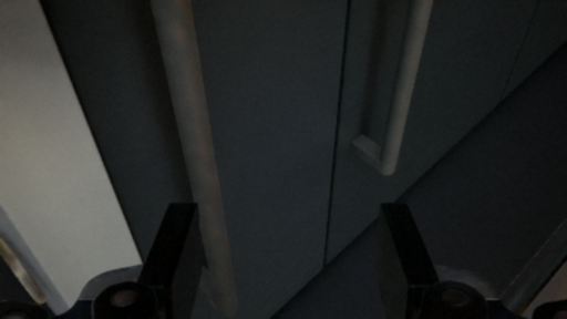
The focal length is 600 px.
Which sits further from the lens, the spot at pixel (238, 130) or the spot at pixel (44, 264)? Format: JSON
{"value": "spot at pixel (238, 130)"}
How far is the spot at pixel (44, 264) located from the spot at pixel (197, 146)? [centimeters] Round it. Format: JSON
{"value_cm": 8}
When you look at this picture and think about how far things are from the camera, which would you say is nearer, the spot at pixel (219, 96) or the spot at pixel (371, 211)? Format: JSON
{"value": "spot at pixel (219, 96)"}
